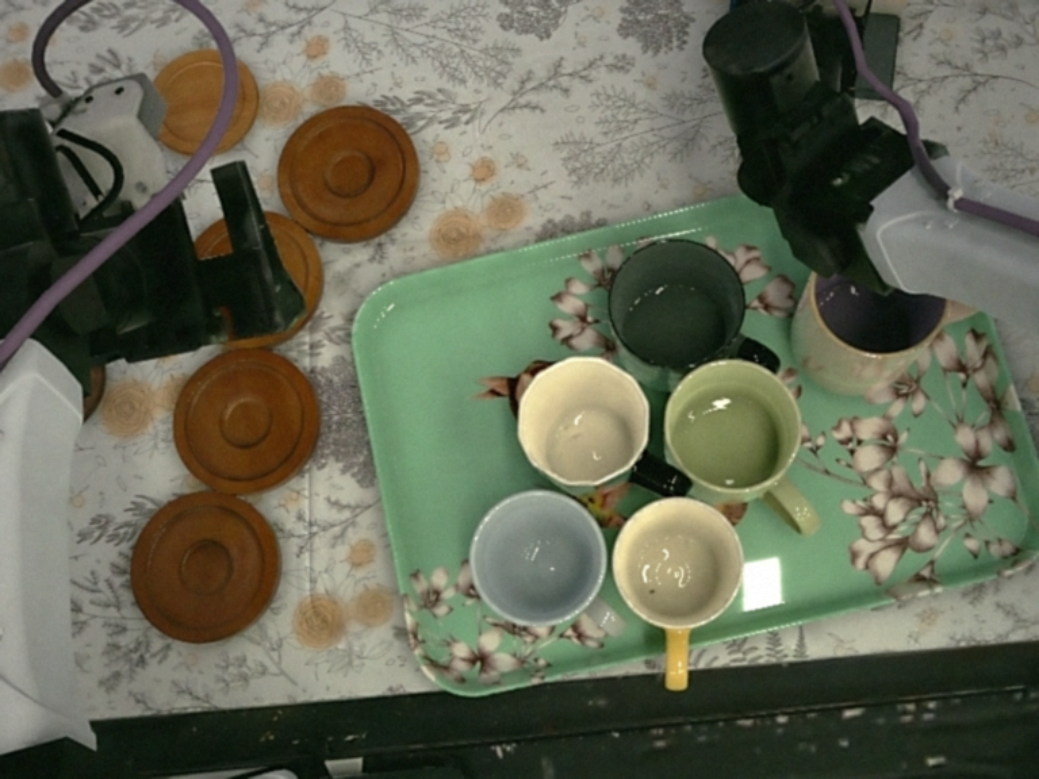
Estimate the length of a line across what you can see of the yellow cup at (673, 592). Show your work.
Actual size ≈ 7.5 cm
Opposite edges: (634, 612), (743, 558)
Size in the image = √((743 − 634)² + (612 − 558)²) = 122 px
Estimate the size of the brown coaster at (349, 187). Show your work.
Actual size ≈ 11.0 cm
Opposite edges: (284, 206), (412, 142)
Size in the image = √((412 − 284)² + (206 − 142)²) = 143 px
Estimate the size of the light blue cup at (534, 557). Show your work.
Actual size ≈ 8.7 cm
Opposite edges: (469, 549), (605, 567)
Size in the image = √((605 − 469)² + (567 − 549)²) = 137 px
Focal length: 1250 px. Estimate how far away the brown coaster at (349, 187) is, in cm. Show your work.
Depth = focal length × actual size / size in the image = 1250 × 11.0 / 143 = 96.2 cm
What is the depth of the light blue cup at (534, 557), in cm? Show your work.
Depth = focal length × actual size / size in the image = 1250 × 8.7 / 137 = 79.4 cm
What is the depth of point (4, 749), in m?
0.432
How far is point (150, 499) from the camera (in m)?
0.927
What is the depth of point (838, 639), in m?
0.857
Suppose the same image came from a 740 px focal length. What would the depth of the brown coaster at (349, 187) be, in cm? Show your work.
Depth = focal length × actual size / size in the image = 740 × 11.0 / 143 = 56.9 cm
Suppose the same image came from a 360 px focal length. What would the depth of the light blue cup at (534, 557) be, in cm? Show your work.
Depth = focal length × actual size / size in the image = 360 × 8.7 / 137 = 22.9 cm
